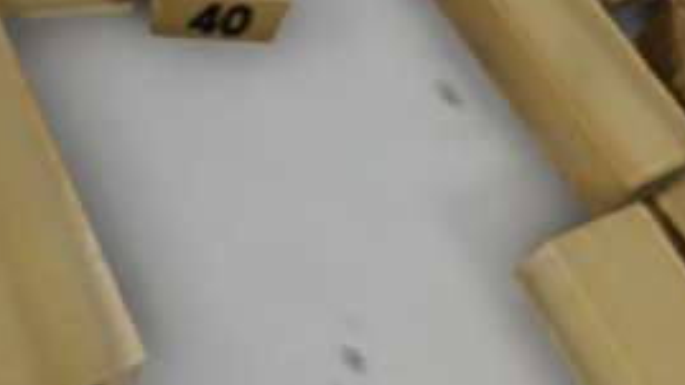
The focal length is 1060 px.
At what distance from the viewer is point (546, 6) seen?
0.15m

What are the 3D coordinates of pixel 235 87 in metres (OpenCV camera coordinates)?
(-0.014, -0.014, 0.136)

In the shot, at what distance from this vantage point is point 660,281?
0.435 feet

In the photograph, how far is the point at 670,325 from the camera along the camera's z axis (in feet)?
0.43

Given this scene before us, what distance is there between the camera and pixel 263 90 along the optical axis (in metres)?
0.14

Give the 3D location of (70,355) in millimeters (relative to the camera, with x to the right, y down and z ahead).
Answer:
(-27, 16, 102)

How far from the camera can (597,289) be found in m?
0.13

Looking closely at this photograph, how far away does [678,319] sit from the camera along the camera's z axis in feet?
0.43

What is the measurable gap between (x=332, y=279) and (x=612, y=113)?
0.148ft

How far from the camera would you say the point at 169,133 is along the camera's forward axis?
0.13 meters

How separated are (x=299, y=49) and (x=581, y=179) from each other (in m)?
0.04

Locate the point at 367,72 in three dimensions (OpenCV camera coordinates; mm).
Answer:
(3, -16, 145)

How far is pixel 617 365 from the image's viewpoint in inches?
4.97

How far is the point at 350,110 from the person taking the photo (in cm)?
14.0
